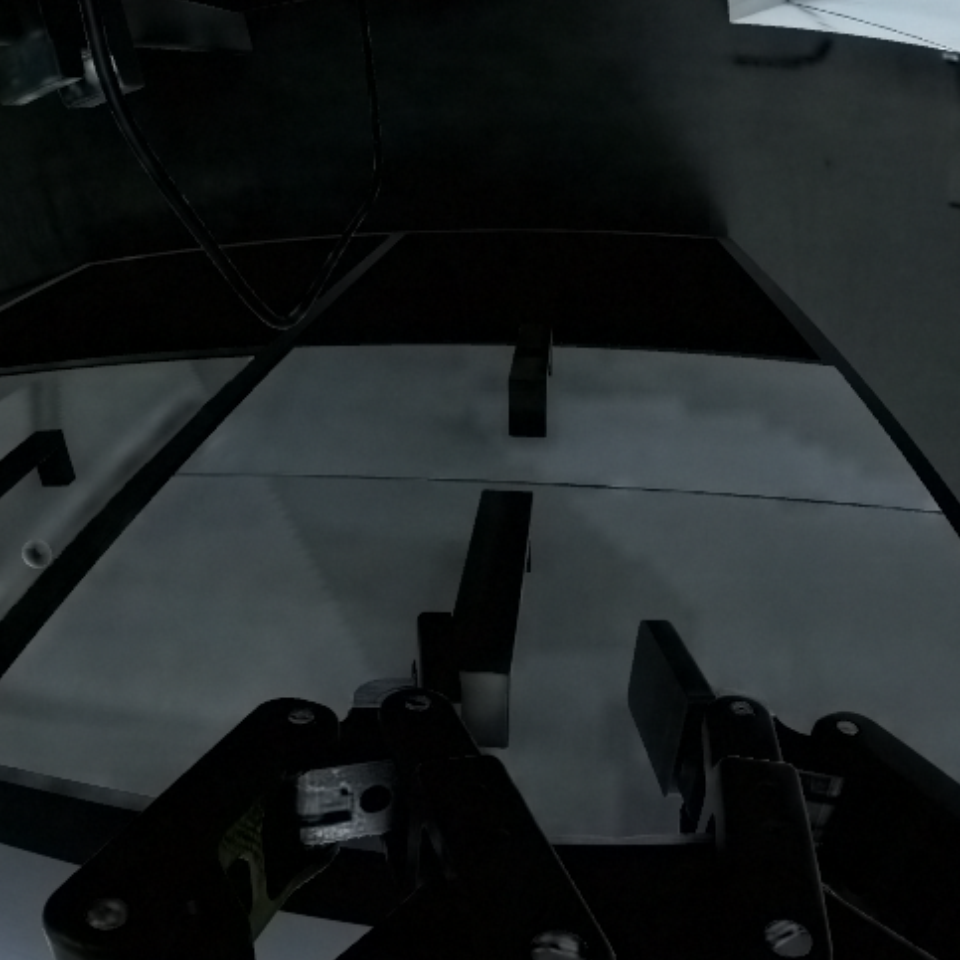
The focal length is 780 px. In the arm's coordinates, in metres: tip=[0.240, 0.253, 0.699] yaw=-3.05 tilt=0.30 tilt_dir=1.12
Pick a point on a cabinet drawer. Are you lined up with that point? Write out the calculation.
Cabinet drawer: at (470, 402)
Going straight down, the gripper lands at: (567, 201)
Gap right in the picture ≈ -0.041 m
Gap up in the picture ≈ -0.032 m
Picture right, in the arm's axes = (cos(yaw), sin(yaw)) = (cos(-3.05), sin(-3.05)) = (-0.996, -0.091)
Picture up, in the arm's axes = (-sin(yaw), cos(yaw)) = (0.091, -0.996)
Move = gap right * picture right + gap up * picture up = -0.041 * (-0.996, -0.091) + (-0.032) * (0.091, -0.996) = (0.038, 0.036) m
Target = tip + move = (0.240, 0.253) + (0.038, 0.036) = (0.278, 0.289) m
Distance to move = sqrt(0.038^2 + 0.036^2) = 0.052 m
Lined up (within 0.02 m)? 0.052 >= 0.02, so no
